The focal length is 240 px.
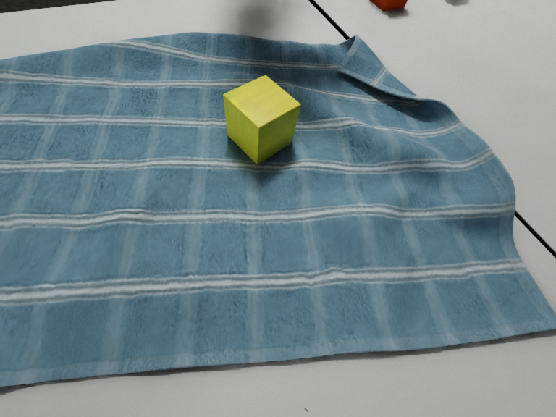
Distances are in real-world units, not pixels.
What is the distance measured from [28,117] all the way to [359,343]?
36.9 cm

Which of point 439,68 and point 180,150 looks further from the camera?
point 439,68

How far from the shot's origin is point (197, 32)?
0.310 metres

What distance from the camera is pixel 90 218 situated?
19.8 cm

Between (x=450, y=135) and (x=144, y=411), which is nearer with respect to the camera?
(x=144, y=411)

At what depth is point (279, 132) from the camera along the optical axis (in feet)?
0.728

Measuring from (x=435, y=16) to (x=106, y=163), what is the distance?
22.60 inches

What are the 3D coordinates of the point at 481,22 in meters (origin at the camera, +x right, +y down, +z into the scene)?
(0.369, -0.336, 0.427)

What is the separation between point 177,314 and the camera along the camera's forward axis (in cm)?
17.3

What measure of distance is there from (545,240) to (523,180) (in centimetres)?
7.2

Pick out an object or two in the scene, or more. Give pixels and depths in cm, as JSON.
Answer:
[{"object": "yellow block", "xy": [255, 102], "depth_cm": 20.7}]

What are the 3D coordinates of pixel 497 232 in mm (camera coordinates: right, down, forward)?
(206, 23, 221)

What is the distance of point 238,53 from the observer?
316mm

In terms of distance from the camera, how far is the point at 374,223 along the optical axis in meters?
0.205

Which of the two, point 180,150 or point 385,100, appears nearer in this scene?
point 180,150

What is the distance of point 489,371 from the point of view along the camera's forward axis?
0.177 meters

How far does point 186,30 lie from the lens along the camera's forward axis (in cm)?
33.8

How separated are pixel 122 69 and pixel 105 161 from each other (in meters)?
0.133
